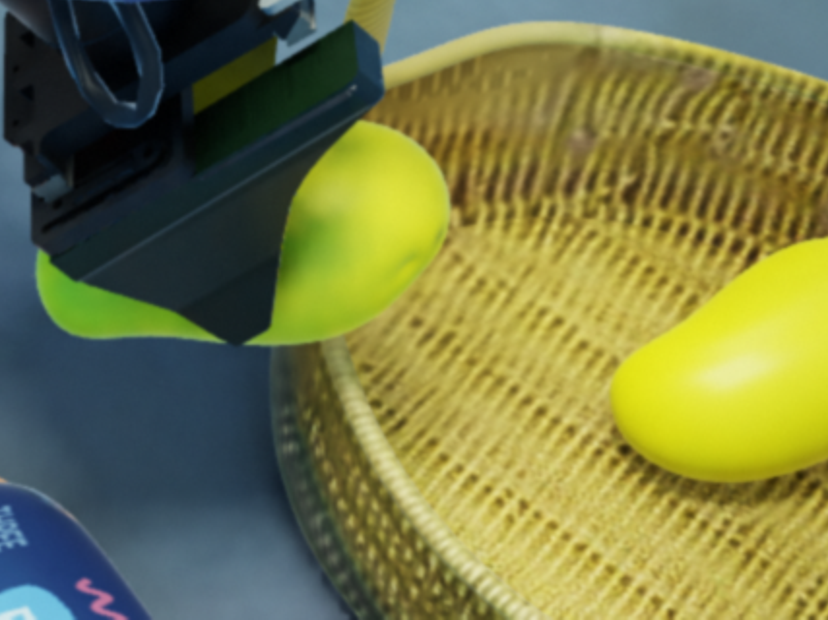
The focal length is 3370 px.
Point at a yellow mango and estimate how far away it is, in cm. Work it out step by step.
Position in the image: (803, 378)
Edges: (729, 283), (819, 462)
Span in pixels = sqrt((819 - 729)^2 + (462 - 283)^2) = 200 px
Actual span: about 6.2 cm
Distance from the camera = focal length * actual span / span in pixels = 3370 * 6.2 / 200 = 104.5 cm
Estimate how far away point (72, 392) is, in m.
1.047
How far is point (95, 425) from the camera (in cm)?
104.1
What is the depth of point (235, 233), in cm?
87.6
